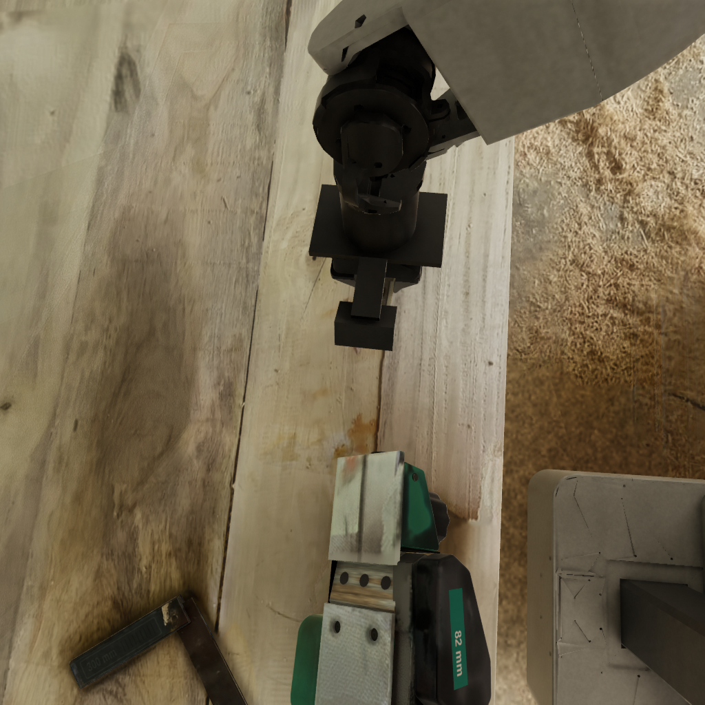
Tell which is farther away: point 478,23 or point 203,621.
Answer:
Point 203,621 is the farther one.
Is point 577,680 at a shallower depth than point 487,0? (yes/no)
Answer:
No
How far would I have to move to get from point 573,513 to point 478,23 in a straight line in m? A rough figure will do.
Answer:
The distance is about 0.98 m.
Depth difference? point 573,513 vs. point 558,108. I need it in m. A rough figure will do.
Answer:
Just about 0.75 m.
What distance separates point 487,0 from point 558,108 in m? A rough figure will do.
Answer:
It comes to 0.07 m.
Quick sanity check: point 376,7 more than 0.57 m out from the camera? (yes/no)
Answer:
No
